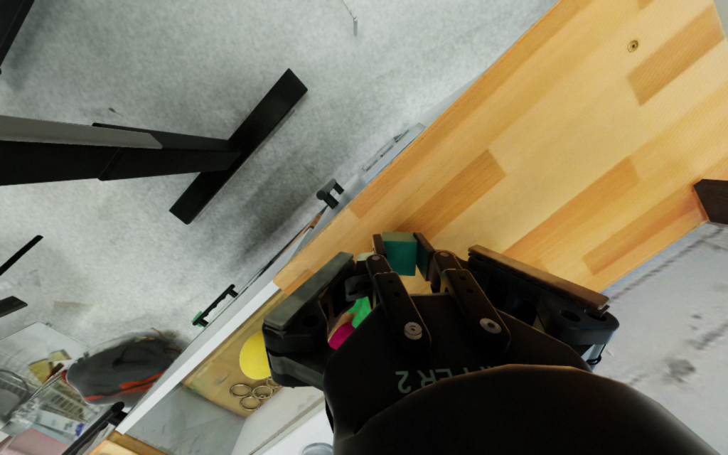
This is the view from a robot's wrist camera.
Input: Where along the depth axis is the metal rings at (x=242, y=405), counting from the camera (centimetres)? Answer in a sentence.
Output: It's roughly 38.3 cm from the lens.
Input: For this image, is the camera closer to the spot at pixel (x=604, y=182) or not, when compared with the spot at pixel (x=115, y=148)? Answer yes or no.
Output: Yes.
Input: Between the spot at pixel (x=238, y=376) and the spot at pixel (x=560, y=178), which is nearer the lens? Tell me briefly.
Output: Going with the spot at pixel (x=560, y=178).
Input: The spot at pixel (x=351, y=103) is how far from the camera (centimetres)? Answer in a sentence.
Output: It's 67.4 cm away.
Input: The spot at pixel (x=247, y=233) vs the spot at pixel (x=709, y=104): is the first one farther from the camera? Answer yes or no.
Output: Yes.
